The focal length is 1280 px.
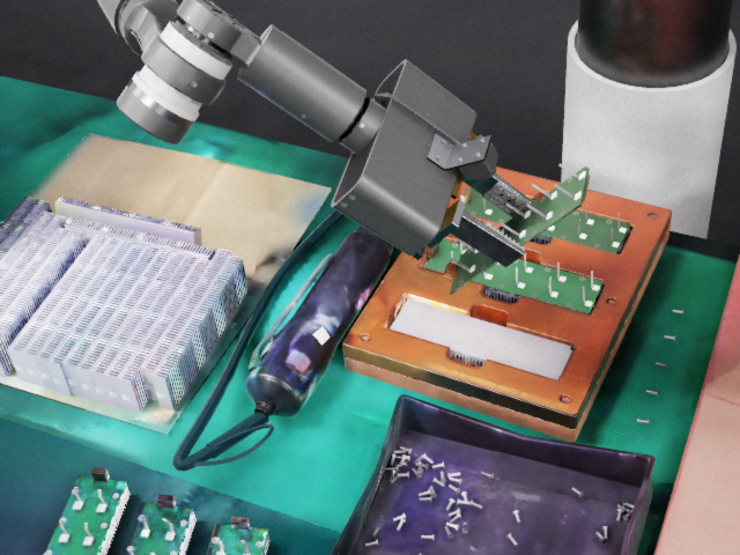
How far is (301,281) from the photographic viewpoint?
1280 millimetres

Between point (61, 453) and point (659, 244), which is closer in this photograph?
point (61, 453)

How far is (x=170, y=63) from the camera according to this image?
925 mm

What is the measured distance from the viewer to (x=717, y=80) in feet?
4.387

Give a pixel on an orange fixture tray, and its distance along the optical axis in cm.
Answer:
(621, 291), 118.8 cm

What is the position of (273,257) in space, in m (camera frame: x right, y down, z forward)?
(-0.098, -0.021, 1.304)

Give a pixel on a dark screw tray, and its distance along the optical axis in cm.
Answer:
(614, 476), 107.4 cm

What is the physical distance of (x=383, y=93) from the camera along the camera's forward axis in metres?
1.020

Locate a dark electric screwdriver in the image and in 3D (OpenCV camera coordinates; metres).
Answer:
(330, 309), at (-0.037, 0.029, 1.179)

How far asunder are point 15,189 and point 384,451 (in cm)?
58.3

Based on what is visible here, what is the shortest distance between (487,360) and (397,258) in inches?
6.21

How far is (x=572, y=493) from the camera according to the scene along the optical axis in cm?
107.3

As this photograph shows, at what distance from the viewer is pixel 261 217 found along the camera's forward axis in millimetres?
1348

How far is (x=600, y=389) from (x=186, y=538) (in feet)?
1.277

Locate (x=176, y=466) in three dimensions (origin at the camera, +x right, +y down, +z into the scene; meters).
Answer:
(-0.162, 0.159, 1.074)

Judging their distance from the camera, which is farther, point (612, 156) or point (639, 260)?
point (612, 156)

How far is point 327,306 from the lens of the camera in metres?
1.180

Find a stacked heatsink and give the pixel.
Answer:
[132, 386]

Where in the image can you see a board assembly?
(534, 224)

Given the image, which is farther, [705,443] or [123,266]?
[123,266]

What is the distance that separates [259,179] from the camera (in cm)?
139.2

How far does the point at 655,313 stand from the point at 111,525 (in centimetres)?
53.6
